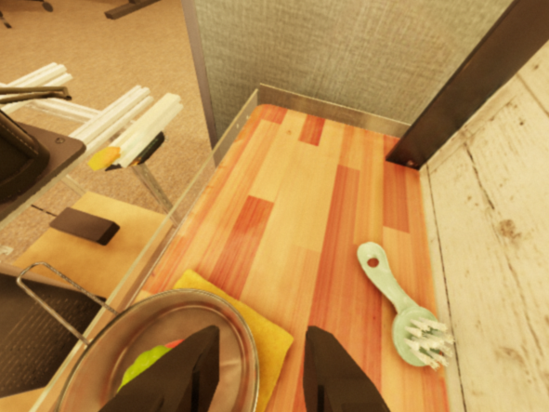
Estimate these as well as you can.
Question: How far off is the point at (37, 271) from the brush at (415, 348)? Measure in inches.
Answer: Around 29.3 in.

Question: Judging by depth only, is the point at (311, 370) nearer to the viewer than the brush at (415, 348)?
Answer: Yep.

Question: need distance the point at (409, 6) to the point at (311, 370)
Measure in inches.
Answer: Around 13.3 in.

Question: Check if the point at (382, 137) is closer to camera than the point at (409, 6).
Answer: Nope.

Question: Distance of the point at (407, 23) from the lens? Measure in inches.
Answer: Around 8.9 in.

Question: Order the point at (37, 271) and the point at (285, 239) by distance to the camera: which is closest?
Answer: The point at (285, 239).

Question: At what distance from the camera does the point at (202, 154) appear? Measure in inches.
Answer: Around 37.8 in.

